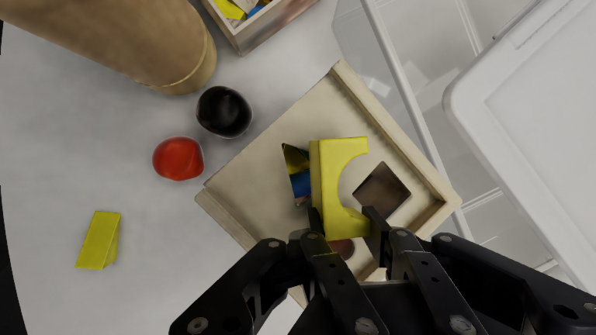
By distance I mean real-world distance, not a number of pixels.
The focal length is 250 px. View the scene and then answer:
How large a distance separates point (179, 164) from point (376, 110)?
7.92 inches

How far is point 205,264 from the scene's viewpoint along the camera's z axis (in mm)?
316

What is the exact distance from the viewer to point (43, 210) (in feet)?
0.97

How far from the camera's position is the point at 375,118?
0.17 metres

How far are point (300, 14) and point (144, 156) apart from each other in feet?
0.83

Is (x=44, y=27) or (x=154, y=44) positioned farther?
(x=154, y=44)

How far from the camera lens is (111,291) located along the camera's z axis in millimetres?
311

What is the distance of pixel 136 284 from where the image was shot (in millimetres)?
312

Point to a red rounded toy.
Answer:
(180, 166)

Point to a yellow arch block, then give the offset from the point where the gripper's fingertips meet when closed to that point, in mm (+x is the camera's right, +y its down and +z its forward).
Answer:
(323, 194), offset (-13, -20, -25)

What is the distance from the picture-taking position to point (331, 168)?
142mm

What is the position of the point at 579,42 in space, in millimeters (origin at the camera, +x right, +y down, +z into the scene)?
(224, -100, 198)

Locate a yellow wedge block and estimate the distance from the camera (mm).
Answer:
(89, 257), 283 mm

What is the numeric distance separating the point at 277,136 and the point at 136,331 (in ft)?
1.08

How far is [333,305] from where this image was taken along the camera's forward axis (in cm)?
7.4

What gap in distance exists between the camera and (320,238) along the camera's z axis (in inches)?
4.63

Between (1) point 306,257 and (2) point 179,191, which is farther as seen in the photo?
(2) point 179,191

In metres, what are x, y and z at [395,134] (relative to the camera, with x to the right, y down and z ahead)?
(0.068, -0.023, 0.174)

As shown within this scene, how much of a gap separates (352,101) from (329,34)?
0.17m

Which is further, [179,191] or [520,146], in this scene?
[179,191]
